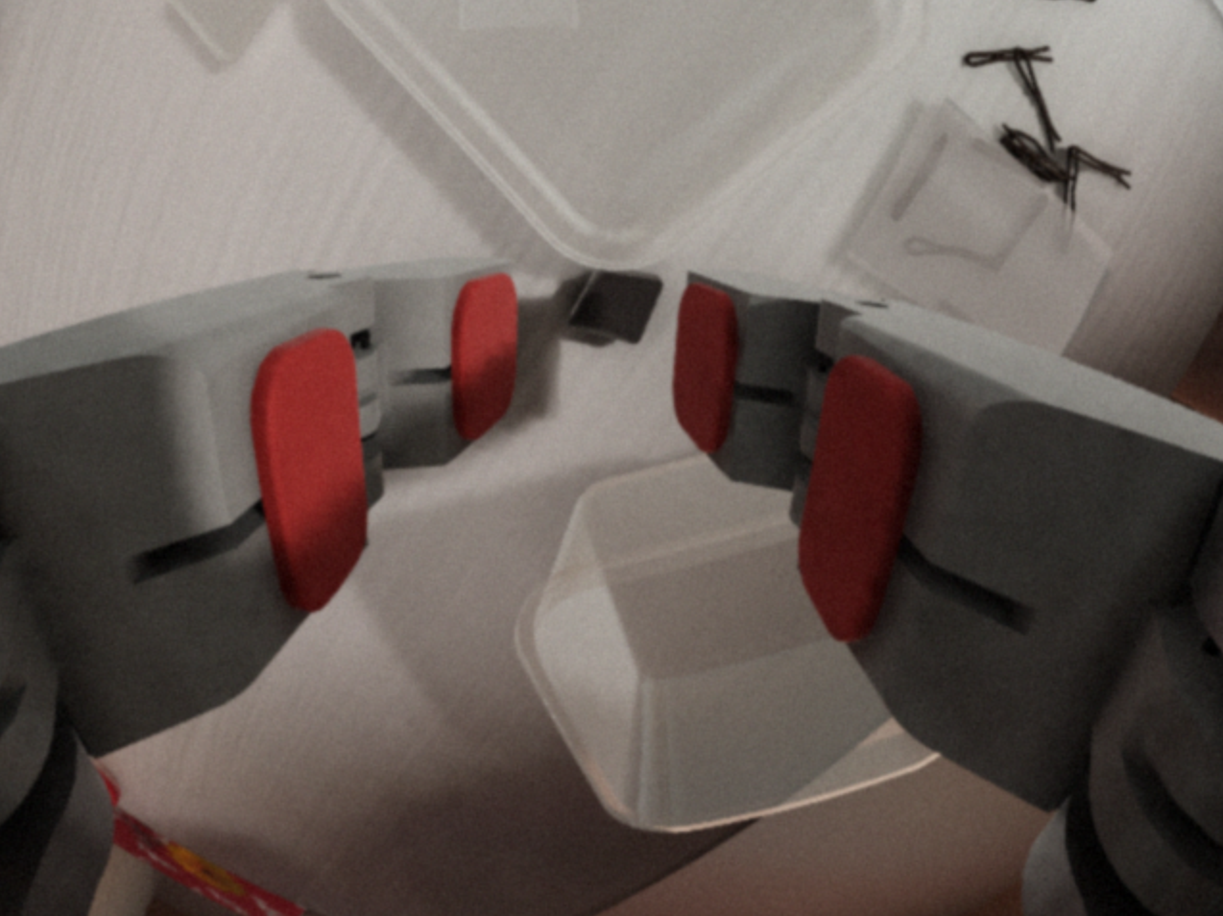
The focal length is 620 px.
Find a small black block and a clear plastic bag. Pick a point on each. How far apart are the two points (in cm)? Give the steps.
Small black block: at (605, 312), depth ~ 17.8 cm
Clear plastic bag: at (974, 254), depth ~ 17.6 cm
Offset in the image plane ~ 12.2 cm
Depth offset = 17.8 - 17.6 = 0.2 cm
Distance = sqrt(offset in the image plane**2 + depth offset**2) = sqrt(12.2**2 + 0.2**2) = 12.2 cm
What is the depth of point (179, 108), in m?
0.160
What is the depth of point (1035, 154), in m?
0.164
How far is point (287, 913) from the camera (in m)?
0.472
